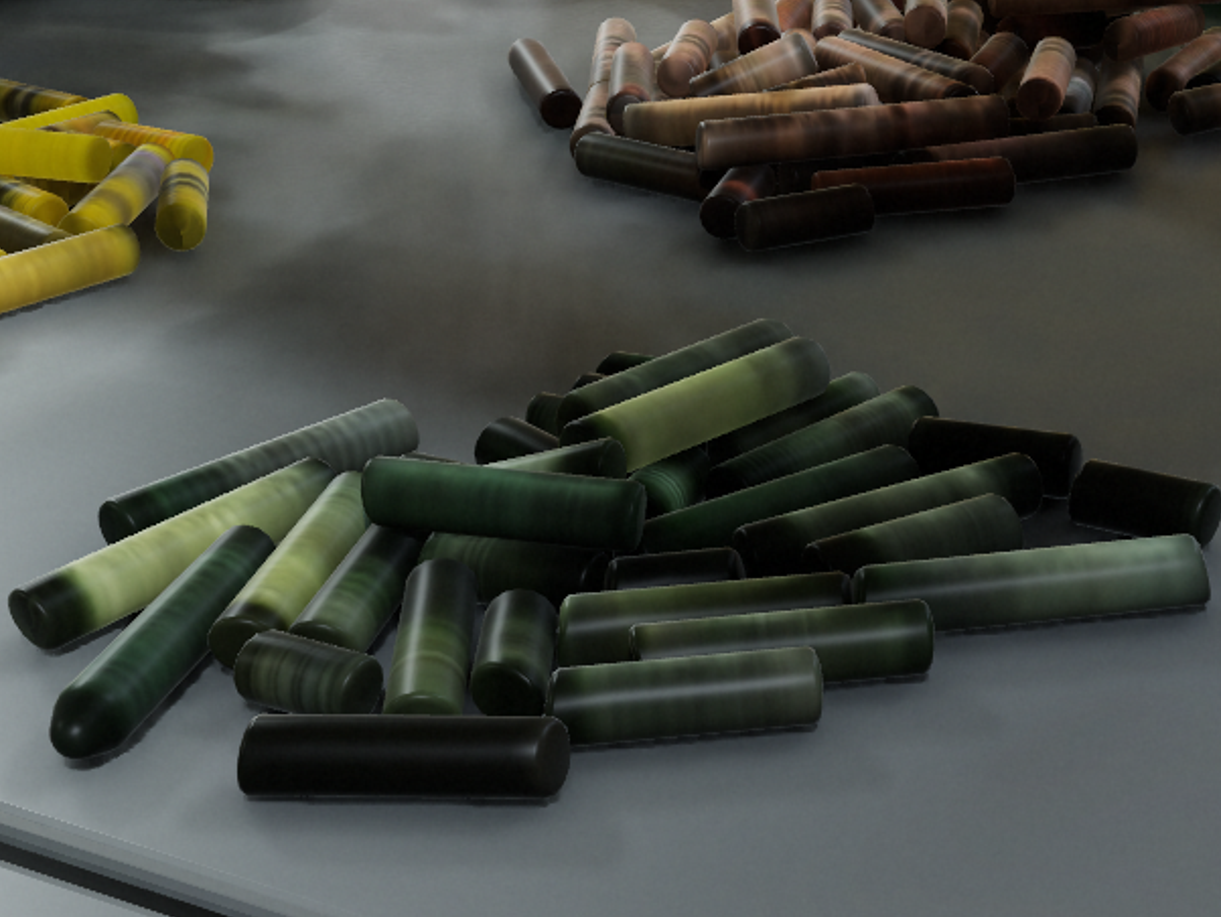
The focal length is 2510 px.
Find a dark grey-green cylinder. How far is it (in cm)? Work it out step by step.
Location: (763, 692)
Opposite edges: (546, 709), (823, 684)
Apparent size = sqrt((823 - 546)**2 + (709 - 684)**2) = 278 px
Actual size ~ 2.8 cm
Depth = focal length * actual size / apparent size = 2510 * 2.8 / 278 = 25.3 cm
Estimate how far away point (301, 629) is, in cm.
26.9
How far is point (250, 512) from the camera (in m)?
0.30
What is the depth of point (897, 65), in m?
0.45
